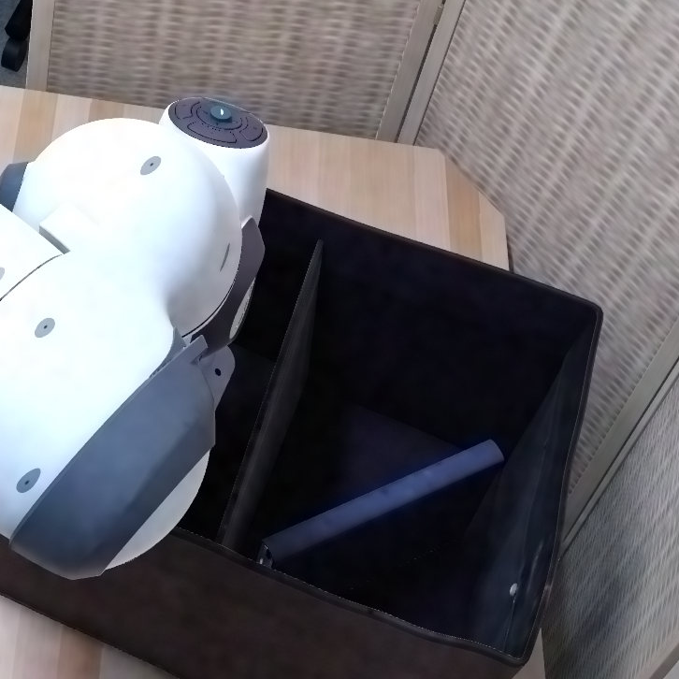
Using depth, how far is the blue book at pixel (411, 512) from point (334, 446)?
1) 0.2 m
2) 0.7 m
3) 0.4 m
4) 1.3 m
1
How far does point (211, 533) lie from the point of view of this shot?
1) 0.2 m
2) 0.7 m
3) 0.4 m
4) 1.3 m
4
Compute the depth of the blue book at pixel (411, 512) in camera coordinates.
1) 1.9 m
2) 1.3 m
2
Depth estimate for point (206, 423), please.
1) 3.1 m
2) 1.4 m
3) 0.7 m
3
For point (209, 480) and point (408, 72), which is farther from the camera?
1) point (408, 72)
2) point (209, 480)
1
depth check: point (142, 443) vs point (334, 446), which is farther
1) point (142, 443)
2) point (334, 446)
2
